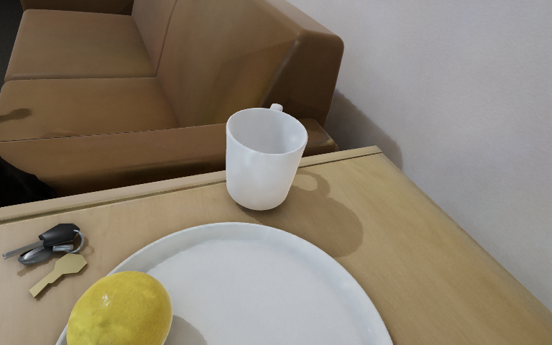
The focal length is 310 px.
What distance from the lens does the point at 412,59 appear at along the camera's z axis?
2.175 ft

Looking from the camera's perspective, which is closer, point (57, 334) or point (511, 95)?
point (57, 334)

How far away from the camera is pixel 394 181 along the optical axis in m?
0.48

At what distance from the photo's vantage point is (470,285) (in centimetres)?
35.6

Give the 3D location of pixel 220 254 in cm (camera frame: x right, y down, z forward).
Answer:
(-5.8, 8.5, 32.0)

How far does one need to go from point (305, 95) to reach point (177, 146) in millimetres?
287

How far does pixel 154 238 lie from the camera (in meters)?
0.33

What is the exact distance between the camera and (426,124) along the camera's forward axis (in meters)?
0.66

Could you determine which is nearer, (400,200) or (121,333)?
(121,333)

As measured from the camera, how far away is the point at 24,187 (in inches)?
15.25

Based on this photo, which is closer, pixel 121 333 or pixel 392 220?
pixel 121 333

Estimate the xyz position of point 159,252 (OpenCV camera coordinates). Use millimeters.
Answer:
(-114, 79, 304)

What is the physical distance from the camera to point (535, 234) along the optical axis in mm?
515

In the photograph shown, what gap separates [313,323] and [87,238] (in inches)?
9.41

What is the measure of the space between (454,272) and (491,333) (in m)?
0.07

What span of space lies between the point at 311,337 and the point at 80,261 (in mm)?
227

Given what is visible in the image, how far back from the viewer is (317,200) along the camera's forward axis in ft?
1.37
